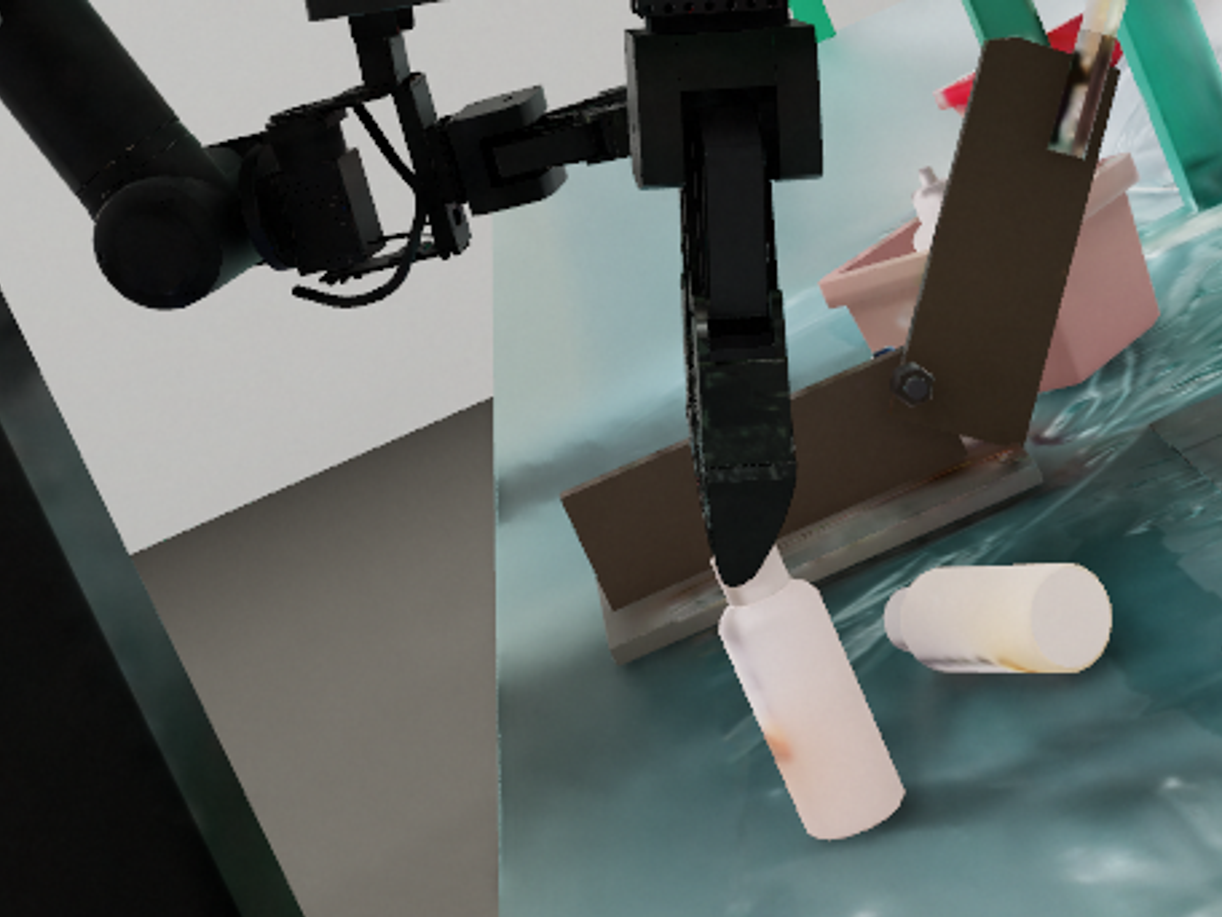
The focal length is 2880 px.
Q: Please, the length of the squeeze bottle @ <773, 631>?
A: 0.089 meters
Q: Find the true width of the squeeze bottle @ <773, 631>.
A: 0.034 meters
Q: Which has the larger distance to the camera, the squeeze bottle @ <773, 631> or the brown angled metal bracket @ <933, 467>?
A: the brown angled metal bracket
